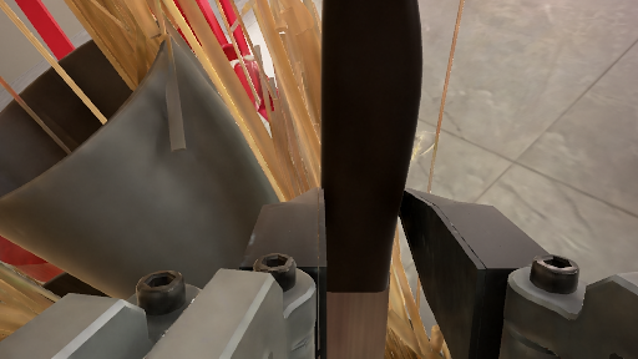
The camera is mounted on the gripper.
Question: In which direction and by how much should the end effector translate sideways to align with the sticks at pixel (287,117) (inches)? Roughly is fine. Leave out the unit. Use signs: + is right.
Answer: -1

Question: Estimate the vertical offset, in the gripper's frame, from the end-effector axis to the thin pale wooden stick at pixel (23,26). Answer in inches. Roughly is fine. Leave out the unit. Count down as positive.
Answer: -2

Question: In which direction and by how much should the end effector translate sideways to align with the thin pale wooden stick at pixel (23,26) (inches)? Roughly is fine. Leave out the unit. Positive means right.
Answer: -6

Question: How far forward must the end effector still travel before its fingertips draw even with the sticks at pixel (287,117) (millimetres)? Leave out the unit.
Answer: 32

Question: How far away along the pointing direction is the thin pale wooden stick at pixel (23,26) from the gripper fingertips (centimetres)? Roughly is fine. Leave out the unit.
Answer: 9

